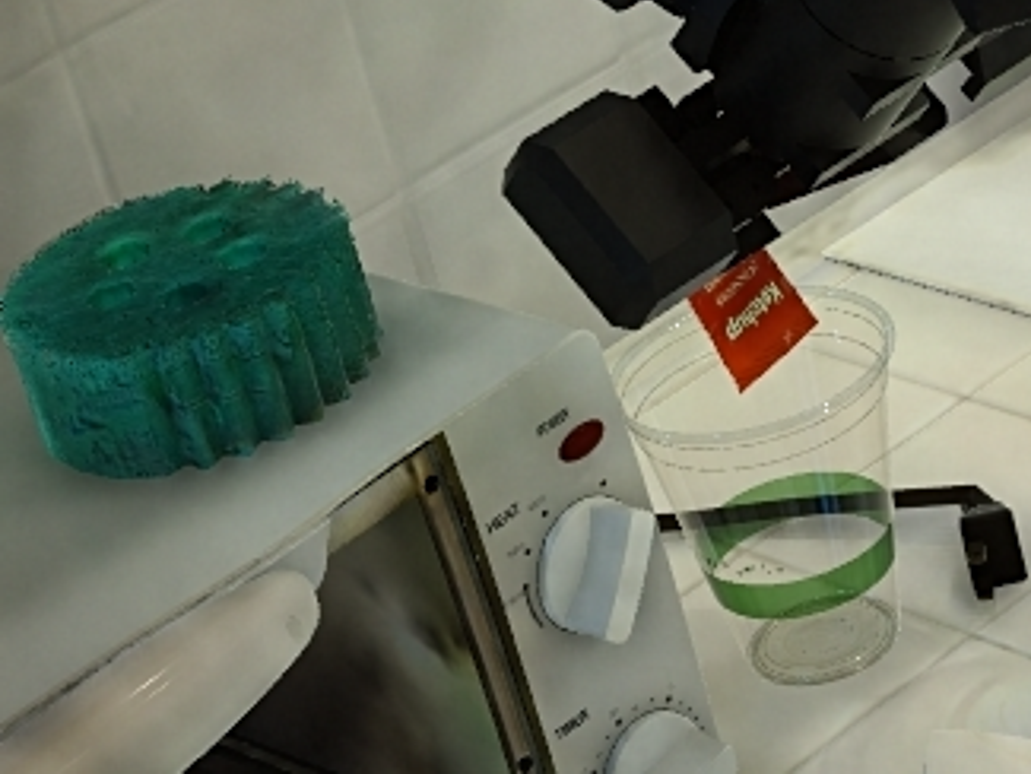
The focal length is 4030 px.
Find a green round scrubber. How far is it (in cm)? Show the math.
Location: (157, 312)
Edges: (22, 378), (364, 273)
Apparent size = √((364 − 22)² + (378 − 273)²) = 358 px
Actual size ≈ 9.8 cm
Distance = focal length × actual size / apparent size = 4030 × 9.8 / 358 = 110.3 cm
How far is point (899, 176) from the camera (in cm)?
161.8
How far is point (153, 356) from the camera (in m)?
1.092
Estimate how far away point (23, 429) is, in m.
1.147
